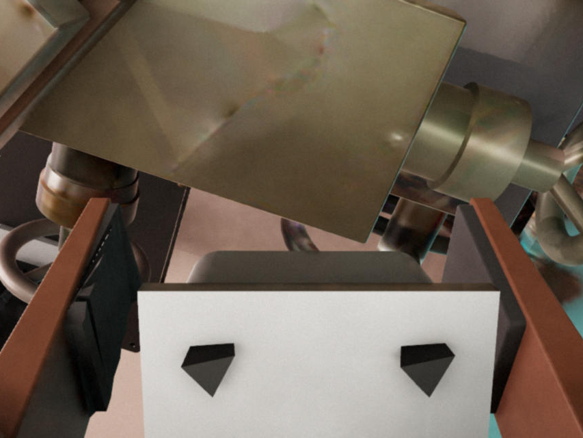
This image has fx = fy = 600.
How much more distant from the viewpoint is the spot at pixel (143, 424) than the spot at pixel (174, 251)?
11.8 in
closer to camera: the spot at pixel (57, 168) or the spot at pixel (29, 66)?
the spot at pixel (29, 66)
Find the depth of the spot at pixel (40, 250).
43.4 in
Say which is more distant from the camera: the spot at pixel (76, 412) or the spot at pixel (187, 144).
the spot at pixel (187, 144)
